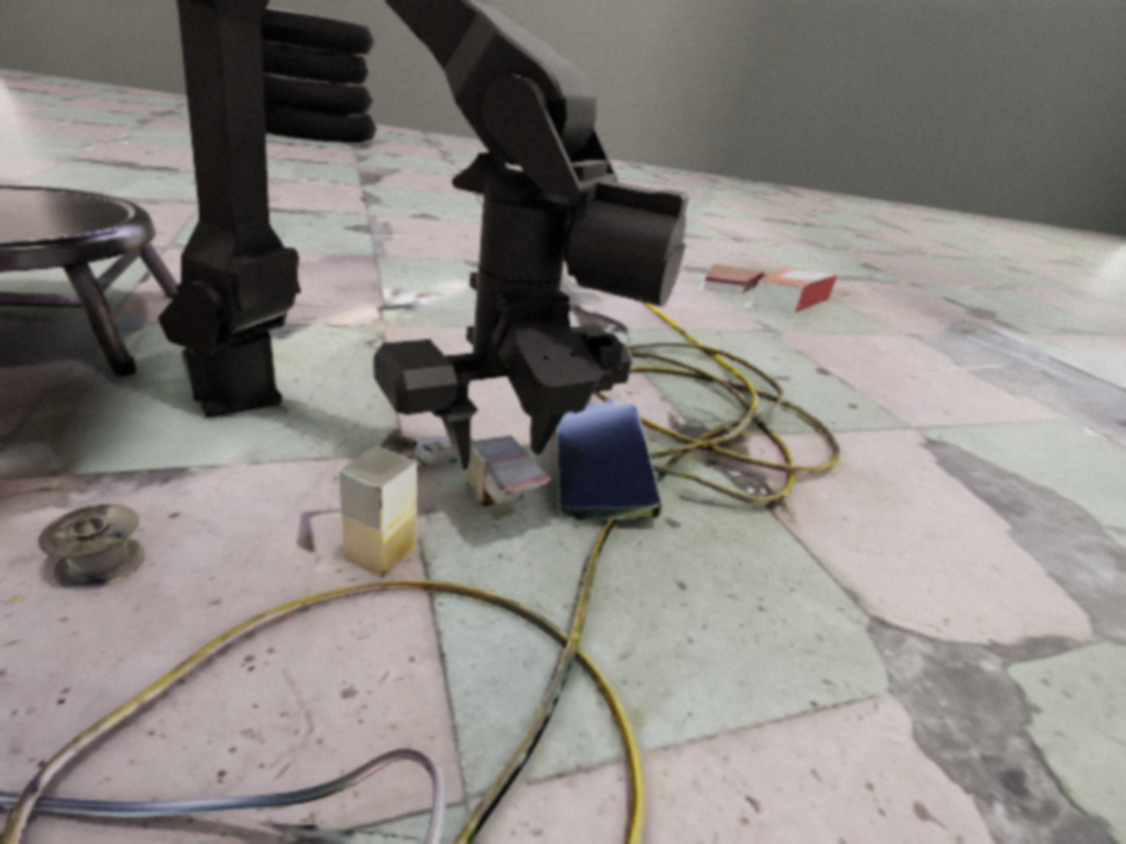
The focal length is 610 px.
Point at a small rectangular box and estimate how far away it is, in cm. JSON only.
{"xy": [380, 484], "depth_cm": 37.1}
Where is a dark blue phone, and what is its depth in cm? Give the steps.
Location: (602, 445)
Edge pixels: (557, 463), (650, 460)
Apparent size = √((650 - 557)² + (463 - 460)²) = 93 px
True size ≈ 8.2 cm
Distance = focal length · true size / apparent size = 610 · 8.2 / 93 = 53.8 cm
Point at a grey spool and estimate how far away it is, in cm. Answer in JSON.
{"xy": [87, 551], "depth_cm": 35.4}
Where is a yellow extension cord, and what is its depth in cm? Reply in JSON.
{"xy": [192, 662], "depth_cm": 32.3}
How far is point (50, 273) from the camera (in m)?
0.770
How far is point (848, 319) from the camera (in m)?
1.097
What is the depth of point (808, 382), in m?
0.811
